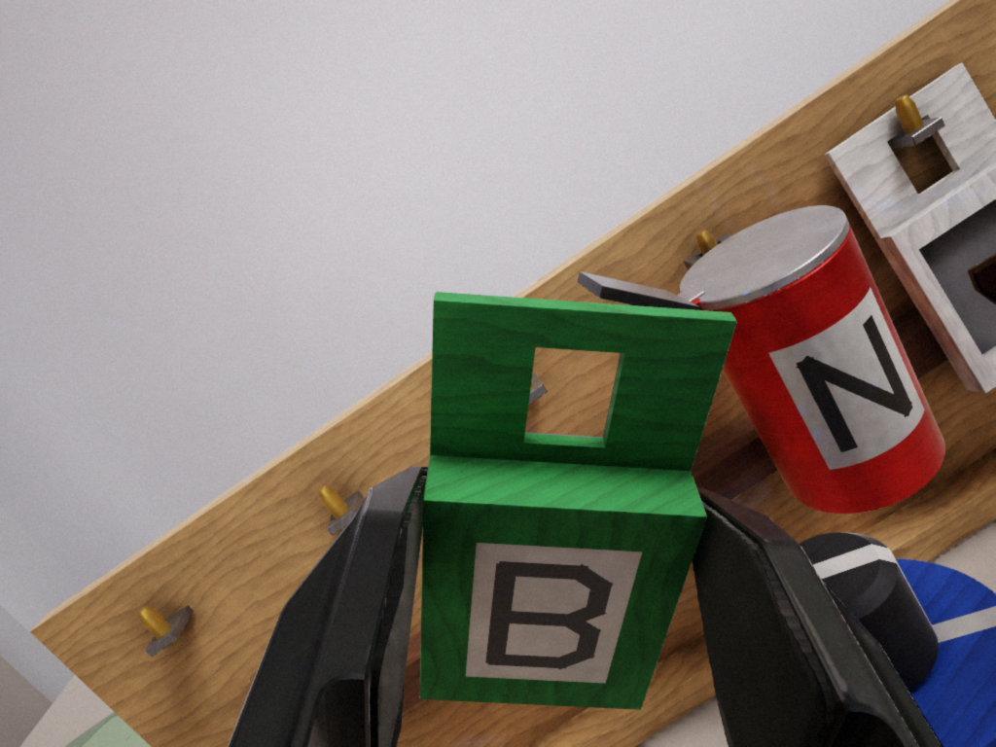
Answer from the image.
[request] is the tin at pixel <864, 446> more right than the gripper fingers
Answer yes or no.
[reply] Yes
[request] How much distance separates the camera from the tin at pixel <864, 446>?
[reply] About 0.163 metres
